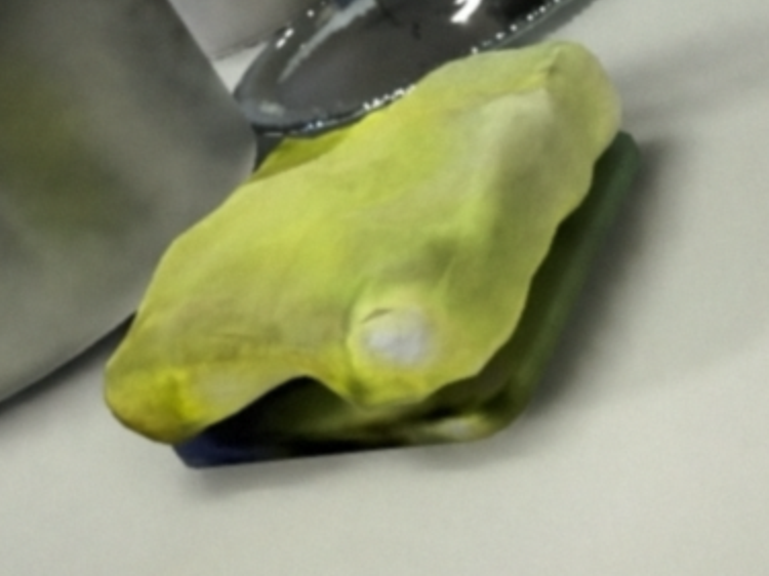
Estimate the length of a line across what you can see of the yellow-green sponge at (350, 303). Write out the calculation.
Actual size: about 6.9 cm
Endpoints: (113, 414), (635, 172)
Size in pixels = sqrt((635 - 113)^2 + (414 - 172)^2) = 575 px
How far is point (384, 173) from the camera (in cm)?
16.4
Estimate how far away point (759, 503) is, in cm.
11.6
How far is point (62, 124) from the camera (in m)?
0.211
